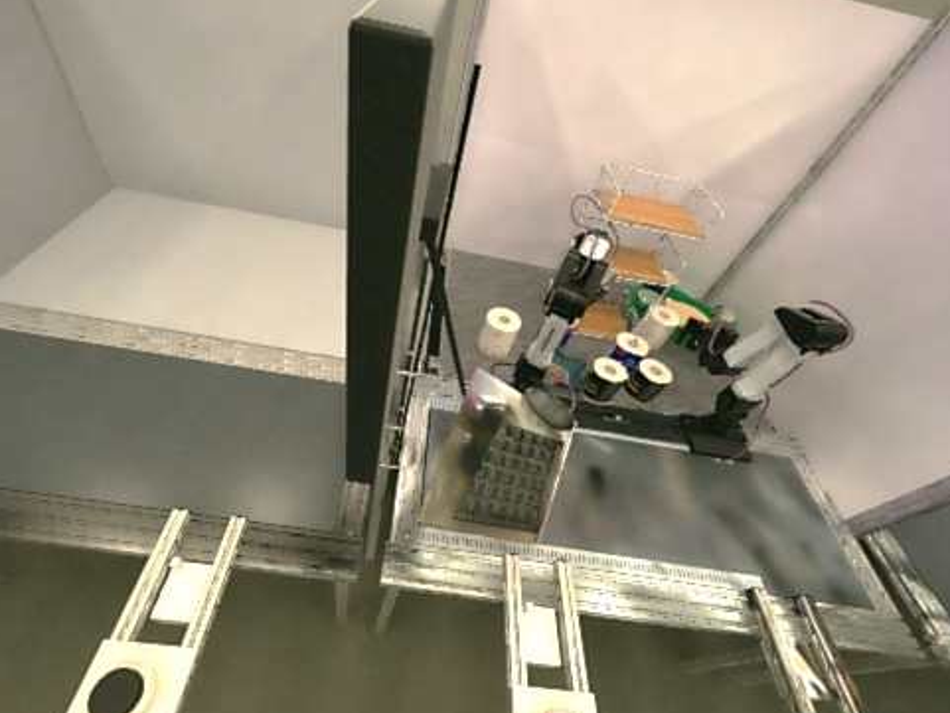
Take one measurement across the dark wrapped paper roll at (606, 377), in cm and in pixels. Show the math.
Physical size: about 14.2 cm
Opposite edges: (590, 401), (617, 361)
Size in the image = sqrt((617 - 590)^2 + (401 - 361)^2) = 48 px
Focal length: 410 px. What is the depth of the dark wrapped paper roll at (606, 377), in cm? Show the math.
Depth = focal length * physical size / size in the image = 410 * 14.2 / 48 = 121.3 cm
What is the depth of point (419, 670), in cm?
140.0
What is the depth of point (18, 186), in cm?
126.1
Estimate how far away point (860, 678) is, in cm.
161.1
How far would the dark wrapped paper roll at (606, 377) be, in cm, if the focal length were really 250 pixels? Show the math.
Depth = focal length * physical size / size in the image = 250 * 14.2 / 48 = 74.0 cm
